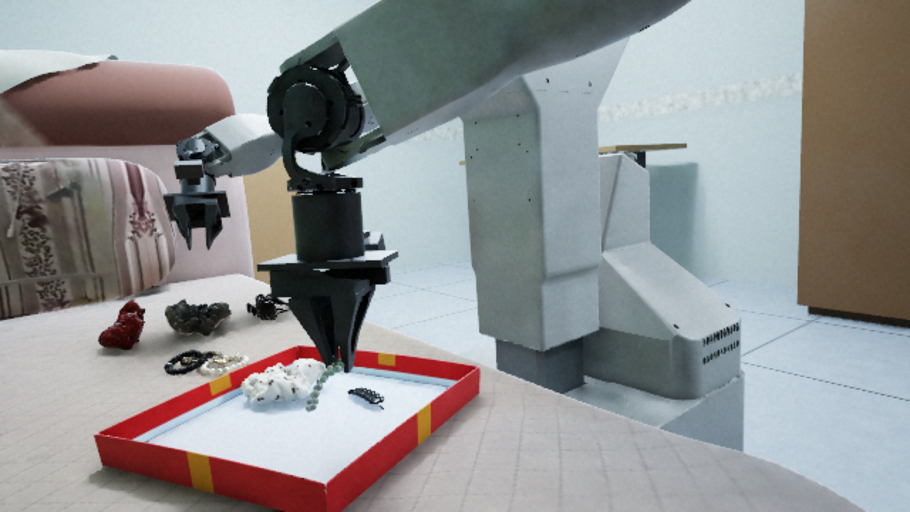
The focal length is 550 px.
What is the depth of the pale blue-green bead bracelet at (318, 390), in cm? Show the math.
Actual span: about 5.0 cm
Edges: (305, 410), (340, 358)
Apparent span = sqrt((340 - 305)^2 + (410 - 358)^2) = 63 px
Distance = focal length * actual span / apparent span = 550 * 5.0 / 63 = 43.7 cm
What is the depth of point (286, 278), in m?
0.440
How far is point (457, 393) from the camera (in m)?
0.561
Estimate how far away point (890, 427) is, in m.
1.262
